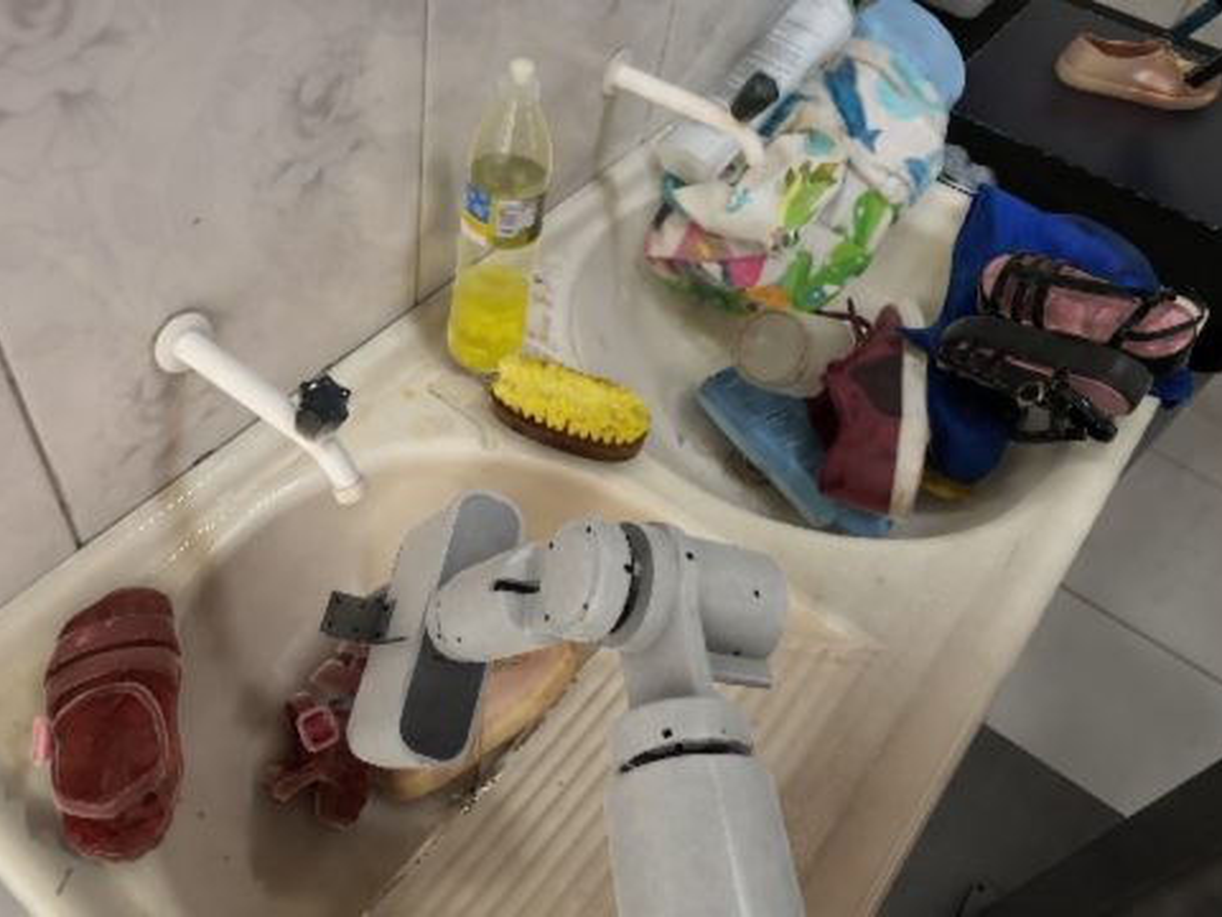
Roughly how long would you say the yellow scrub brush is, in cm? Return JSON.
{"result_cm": 12.4}
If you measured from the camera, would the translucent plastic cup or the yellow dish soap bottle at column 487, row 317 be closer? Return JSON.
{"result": "yellow dish soap bottle"}
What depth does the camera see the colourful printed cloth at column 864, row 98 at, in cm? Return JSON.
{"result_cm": 99.7}
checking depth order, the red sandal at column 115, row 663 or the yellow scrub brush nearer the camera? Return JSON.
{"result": "red sandal"}
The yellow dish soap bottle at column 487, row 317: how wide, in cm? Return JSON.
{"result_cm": 5.6}
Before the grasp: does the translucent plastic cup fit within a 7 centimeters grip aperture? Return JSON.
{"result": false}
